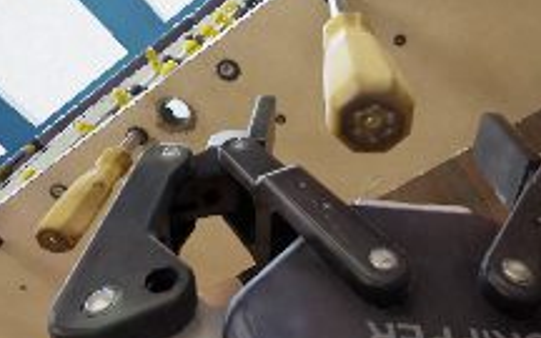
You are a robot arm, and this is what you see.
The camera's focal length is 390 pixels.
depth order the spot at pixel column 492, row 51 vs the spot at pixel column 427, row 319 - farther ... spot at pixel column 492, row 51
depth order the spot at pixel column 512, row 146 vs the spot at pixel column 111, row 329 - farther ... spot at pixel column 512, row 146
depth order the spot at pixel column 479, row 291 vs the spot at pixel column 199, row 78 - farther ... spot at pixel column 199, row 78
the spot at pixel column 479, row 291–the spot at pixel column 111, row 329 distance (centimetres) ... 6.7
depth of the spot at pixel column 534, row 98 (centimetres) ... 42.0
